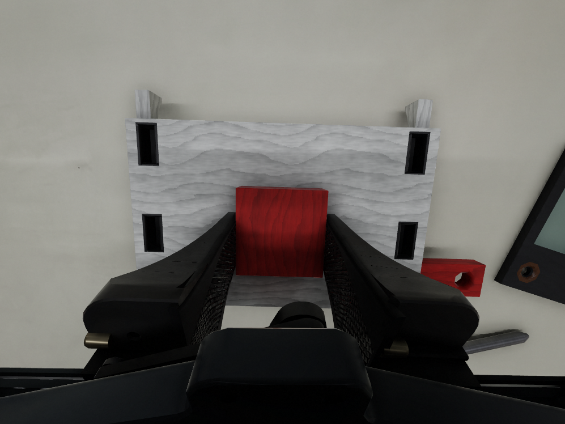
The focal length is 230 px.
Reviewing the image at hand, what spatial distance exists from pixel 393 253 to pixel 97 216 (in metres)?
0.201

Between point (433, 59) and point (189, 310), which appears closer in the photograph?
point (189, 310)

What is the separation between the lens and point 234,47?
0.470 ft

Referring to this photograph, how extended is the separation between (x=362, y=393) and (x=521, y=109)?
211mm

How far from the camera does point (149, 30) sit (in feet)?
0.464

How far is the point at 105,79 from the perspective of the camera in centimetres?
14.7

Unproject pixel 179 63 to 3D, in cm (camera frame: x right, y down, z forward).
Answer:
(-6.6, -9.5, 14.5)

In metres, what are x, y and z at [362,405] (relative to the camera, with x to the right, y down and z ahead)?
(0.010, 0.023, 0.028)

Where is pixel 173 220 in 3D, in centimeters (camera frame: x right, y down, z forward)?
(-6.1, 0.5, 12.5)

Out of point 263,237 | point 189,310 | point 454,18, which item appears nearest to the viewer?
point 189,310

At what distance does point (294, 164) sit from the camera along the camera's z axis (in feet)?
0.397

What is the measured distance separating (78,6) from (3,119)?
0.298ft

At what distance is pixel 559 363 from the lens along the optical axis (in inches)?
7.29

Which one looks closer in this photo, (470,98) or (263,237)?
(263,237)

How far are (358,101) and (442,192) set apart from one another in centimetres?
8.6

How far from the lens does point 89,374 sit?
2.14 inches

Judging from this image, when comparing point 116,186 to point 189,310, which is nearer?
point 189,310

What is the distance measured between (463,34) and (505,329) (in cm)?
21.3

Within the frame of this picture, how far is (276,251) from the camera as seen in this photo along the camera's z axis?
0.369 ft

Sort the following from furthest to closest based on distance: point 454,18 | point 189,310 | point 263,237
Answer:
1. point 454,18
2. point 263,237
3. point 189,310

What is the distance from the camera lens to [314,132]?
0.118m

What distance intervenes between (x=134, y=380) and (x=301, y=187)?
101 millimetres

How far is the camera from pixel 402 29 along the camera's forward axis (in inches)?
5.56
